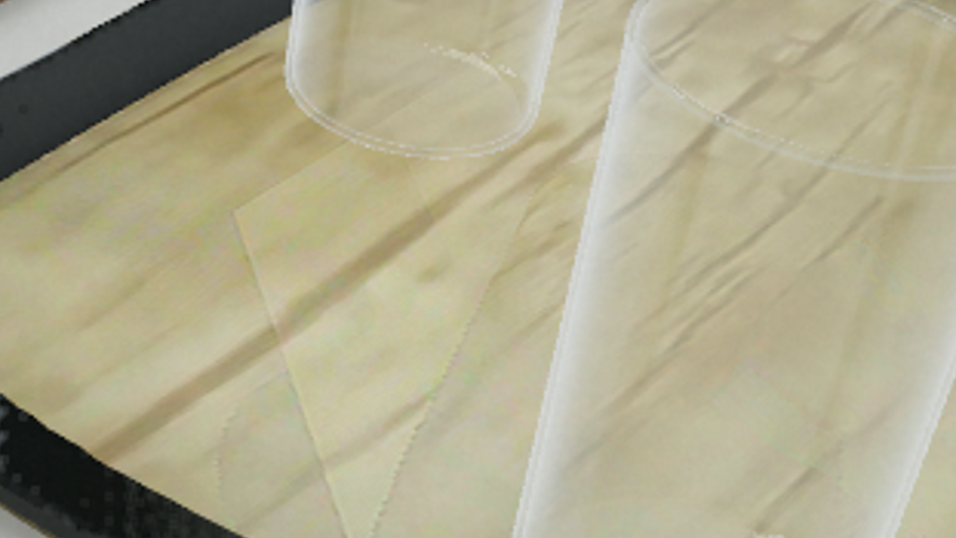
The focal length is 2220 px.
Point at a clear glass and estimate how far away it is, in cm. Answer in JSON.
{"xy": [840, 176], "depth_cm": 32.9}
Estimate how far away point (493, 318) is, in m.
0.50
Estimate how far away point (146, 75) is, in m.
0.56
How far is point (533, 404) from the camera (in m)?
0.47
